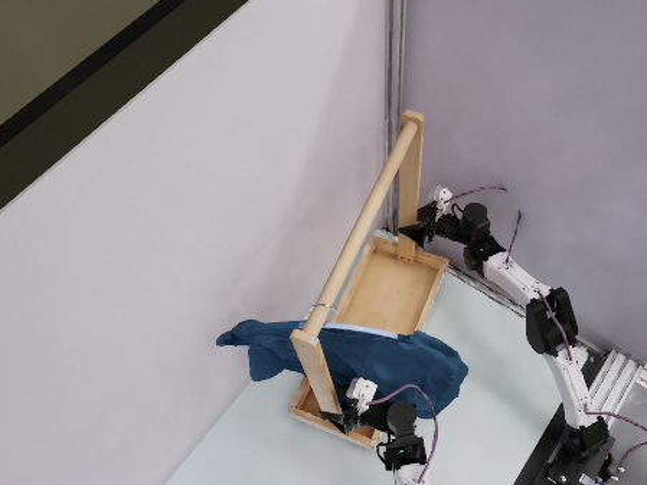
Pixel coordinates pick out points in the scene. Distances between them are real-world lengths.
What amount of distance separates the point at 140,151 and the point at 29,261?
19.5 cm

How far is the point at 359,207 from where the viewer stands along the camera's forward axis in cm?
147.5

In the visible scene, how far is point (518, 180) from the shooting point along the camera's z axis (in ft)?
3.968

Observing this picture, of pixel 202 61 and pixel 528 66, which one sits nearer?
pixel 202 61

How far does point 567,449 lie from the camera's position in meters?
1.240

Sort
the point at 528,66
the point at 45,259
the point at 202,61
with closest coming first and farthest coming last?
the point at 45,259 < the point at 202,61 < the point at 528,66

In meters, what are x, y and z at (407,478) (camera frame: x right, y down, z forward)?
(0.161, 0.455, 0.992)

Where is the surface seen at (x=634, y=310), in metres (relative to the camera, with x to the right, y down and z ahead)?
(0.752, 0.163, 1.247)

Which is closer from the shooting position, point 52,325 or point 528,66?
point 52,325

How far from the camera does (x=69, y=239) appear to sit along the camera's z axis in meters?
0.736

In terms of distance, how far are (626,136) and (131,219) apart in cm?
83.2

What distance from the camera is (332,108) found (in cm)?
110.8

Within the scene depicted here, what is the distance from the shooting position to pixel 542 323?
1.105 meters

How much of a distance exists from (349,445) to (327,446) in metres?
0.055

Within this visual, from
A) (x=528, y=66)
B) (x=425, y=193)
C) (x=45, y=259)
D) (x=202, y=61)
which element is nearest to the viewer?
(x=45, y=259)

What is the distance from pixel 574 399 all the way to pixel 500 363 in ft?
0.938

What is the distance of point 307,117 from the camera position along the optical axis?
105.2 centimetres

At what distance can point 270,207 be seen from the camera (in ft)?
3.614

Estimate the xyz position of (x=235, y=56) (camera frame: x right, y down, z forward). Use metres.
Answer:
(-0.120, -0.258, 0.824)

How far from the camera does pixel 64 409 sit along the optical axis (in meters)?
0.887

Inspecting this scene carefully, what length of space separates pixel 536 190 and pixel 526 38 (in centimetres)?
35.3

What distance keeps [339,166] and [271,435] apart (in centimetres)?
69.8
